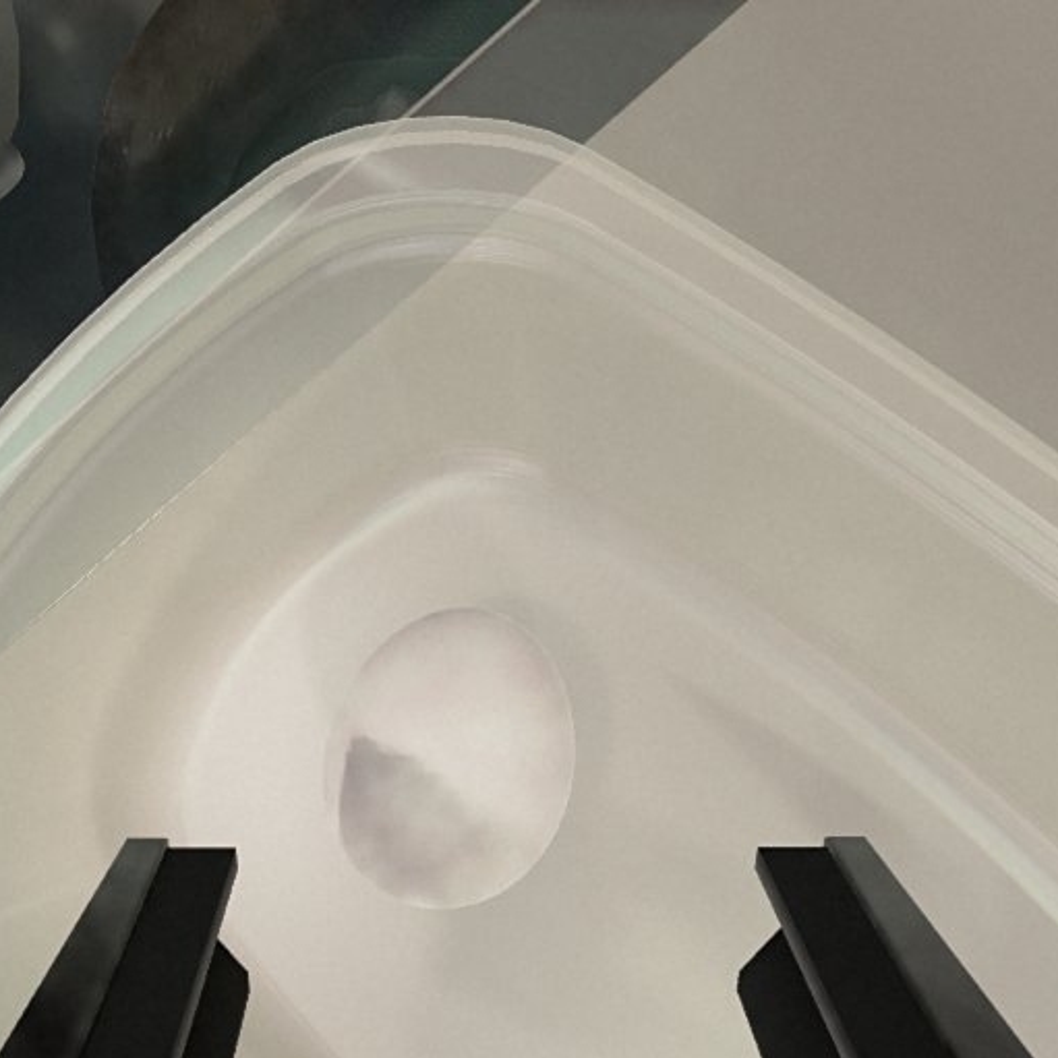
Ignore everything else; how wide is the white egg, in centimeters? 4.0 centimeters or so.
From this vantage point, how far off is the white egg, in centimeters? 14.6 centimeters, roughly.
